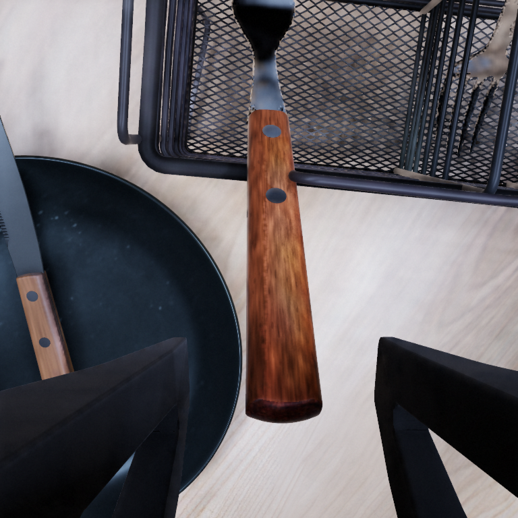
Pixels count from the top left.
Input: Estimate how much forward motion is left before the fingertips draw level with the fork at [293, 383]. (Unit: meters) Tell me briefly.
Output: That'd be 0.009m.
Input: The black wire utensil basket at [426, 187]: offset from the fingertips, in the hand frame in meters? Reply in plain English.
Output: 0.041m to the right, 0.023m up and 0.055m forward in the gripper frame.
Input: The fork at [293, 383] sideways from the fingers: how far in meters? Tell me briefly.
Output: It's 0.003m to the right.
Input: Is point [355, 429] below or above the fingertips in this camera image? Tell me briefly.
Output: In the camera image, point [355, 429] is below the fingertips.
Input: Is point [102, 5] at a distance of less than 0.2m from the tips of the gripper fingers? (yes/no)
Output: no
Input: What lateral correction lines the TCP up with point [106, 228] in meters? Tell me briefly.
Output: Close to 0.086m to the left.
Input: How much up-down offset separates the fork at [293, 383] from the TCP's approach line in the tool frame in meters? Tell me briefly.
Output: Approximately 0.010m down.
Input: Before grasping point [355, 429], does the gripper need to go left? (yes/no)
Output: no
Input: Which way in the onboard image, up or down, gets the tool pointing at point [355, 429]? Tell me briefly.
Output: Looks like down.
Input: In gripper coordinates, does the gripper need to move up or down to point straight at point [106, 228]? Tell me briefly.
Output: The gripper should go down.
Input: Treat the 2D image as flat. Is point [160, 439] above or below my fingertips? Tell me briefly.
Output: In the 2D image, point [160, 439] is below the fingertips.
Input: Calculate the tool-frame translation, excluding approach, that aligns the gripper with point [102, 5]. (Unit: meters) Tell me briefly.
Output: It's 0.084m to the left and 0.081m up.
